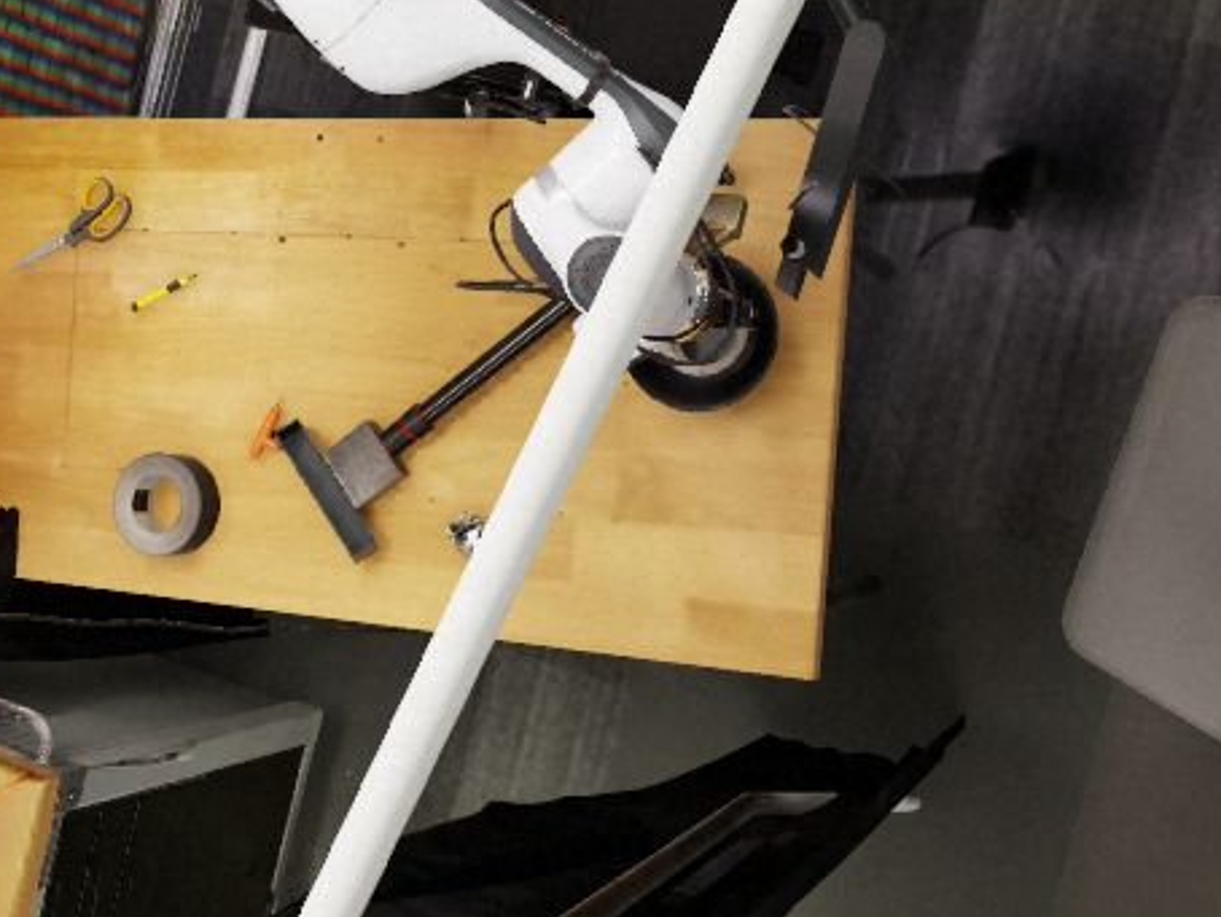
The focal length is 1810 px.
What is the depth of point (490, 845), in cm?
169.8
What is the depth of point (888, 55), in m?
1.592
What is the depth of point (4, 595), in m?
2.316
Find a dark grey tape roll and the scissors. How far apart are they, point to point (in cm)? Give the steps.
Dark grey tape roll: at (189, 485), depth ≈ 217.2 cm
Scissors: at (71, 235), depth ≈ 231.1 cm
Offset across the image ≈ 35.5 cm
Depth offset = 231.1 - 217.2 = 13.9 cm
Total distance = √(offset across the image² + depth offset²) = √(35.5² + 13.9²) = 38.1 cm
